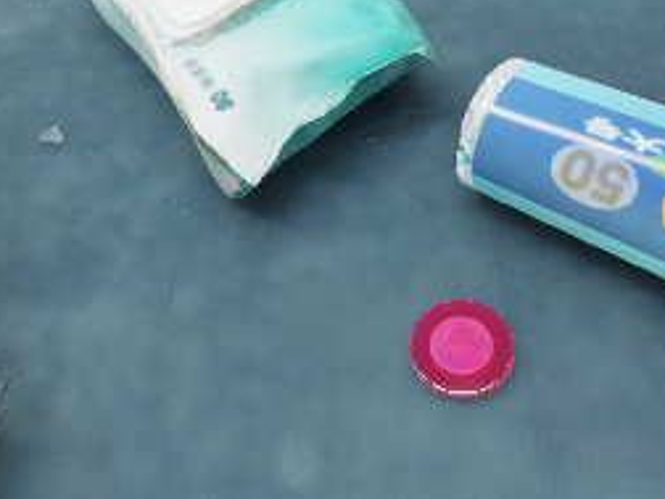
Q1. I'm about to grab the pink round magnet located at (x=484, y=355). How wide is it? Roughly is fine.
A1. 0.03 m.

